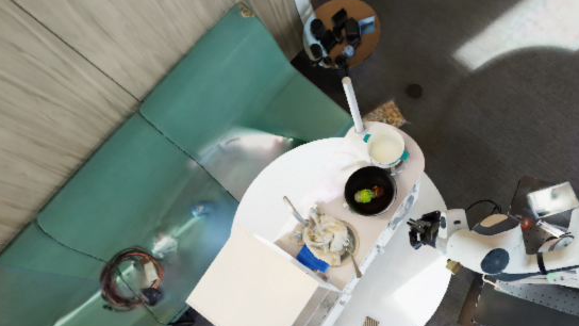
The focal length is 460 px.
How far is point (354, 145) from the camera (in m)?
1.641
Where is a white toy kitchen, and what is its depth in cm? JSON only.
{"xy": [269, 305], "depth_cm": 121.4}
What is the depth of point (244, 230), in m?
1.267
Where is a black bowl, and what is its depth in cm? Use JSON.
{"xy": [376, 176], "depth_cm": 156.0}
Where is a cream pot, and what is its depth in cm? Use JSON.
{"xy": [387, 156], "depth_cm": 157.8}
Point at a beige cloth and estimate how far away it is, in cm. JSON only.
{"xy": [323, 237], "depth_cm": 154.3}
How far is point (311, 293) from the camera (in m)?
1.196
